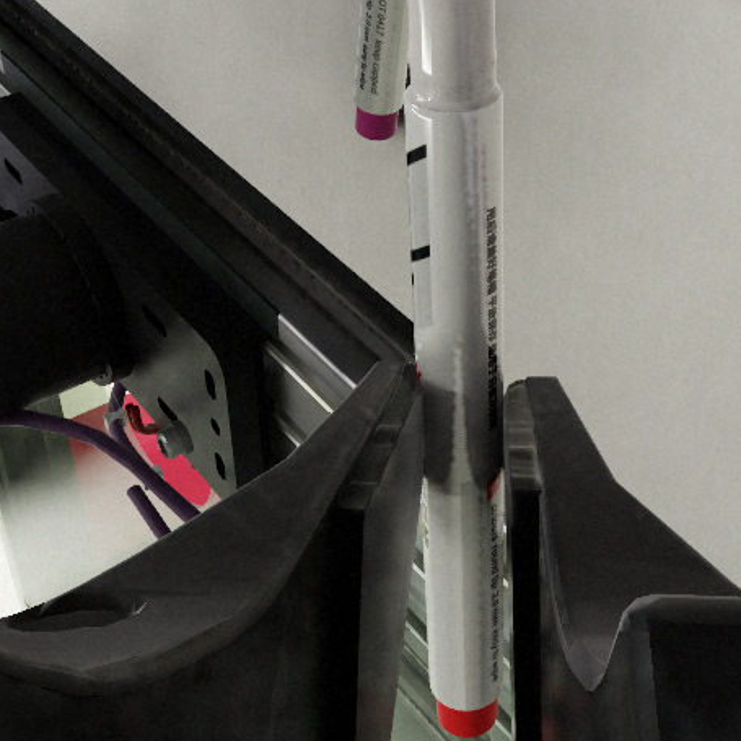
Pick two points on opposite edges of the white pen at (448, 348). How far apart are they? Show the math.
True size ≈ 1.0 cm
Edges: (415, 348), (502, 348)
Size in the image = 502 − 415 = 87 px
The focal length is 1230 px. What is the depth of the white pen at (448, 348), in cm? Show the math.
Depth = focal length × true size ÷ size in the image = 1230 × 1.0 ÷ 87 = 14.1 cm
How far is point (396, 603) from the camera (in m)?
0.133
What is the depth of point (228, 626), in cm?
7.5
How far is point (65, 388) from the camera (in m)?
0.426
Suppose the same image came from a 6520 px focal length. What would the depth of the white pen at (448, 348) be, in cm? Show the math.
Depth = focal length × true size ÷ size in the image = 6520 × 1.0 ÷ 87 = 74.9 cm
